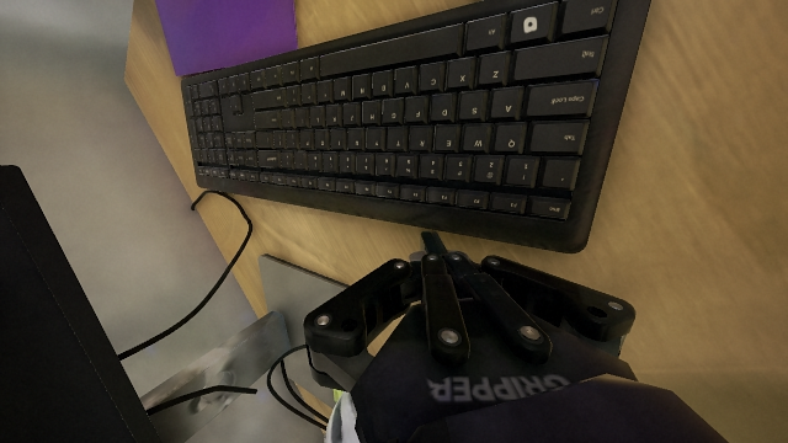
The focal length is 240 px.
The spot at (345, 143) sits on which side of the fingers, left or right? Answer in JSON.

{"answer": "left"}

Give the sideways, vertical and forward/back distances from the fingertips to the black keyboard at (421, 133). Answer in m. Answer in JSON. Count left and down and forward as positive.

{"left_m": 0.005, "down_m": -0.075, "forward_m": 0.018}

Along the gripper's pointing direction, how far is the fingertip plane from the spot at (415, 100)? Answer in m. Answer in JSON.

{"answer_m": 0.024}

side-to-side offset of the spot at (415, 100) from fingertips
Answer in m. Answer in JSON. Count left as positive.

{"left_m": 0.009}

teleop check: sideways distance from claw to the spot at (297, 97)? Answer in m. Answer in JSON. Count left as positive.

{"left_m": 0.107}

